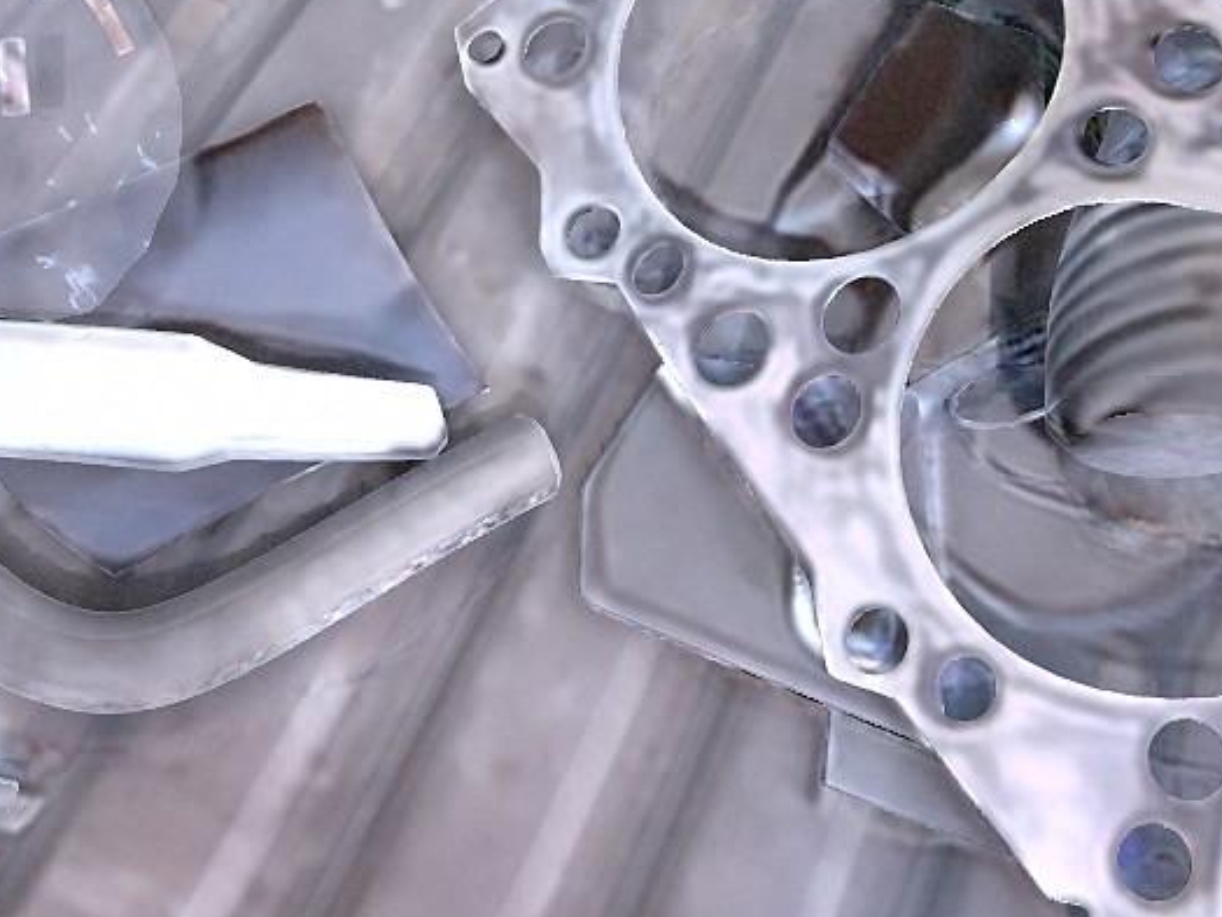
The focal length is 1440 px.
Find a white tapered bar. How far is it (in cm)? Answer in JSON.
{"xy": [211, 397], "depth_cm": 44.2}
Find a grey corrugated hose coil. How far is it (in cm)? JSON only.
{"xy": [1178, 327], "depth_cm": 42.8}
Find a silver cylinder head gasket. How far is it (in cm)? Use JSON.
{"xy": [1073, 787], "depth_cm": 43.1}
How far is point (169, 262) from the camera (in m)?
0.479
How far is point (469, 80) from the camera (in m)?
0.519
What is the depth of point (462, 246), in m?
0.505
